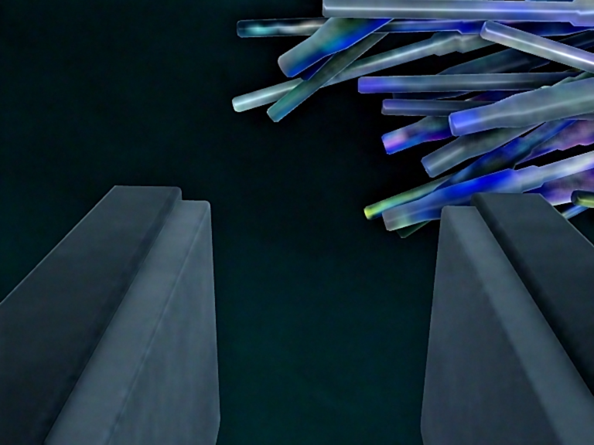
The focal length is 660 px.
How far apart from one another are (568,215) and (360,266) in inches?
1.27

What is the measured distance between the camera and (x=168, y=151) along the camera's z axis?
0.329 ft

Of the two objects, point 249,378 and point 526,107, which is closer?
point 526,107

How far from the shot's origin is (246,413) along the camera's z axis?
117 mm

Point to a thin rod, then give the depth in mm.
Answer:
[434, 205], 90 mm

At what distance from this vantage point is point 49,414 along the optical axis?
1.29 inches

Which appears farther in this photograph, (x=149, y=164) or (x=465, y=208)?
(x=149, y=164)

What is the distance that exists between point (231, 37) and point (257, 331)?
4.8 cm

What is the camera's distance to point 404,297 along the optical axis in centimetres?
10.8

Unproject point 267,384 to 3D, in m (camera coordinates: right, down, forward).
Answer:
(-0.005, 0.028, 0.115)

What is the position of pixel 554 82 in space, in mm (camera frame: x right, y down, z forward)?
(34, -18, 87)

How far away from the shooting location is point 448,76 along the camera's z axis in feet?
0.29

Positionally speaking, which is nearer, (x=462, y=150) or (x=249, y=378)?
(x=462, y=150)

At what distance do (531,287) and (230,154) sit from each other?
0.204 ft

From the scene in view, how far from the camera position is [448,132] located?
93 millimetres

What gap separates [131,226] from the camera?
54 mm

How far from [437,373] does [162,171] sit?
56 millimetres

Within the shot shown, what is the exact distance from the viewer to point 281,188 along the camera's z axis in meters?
0.10
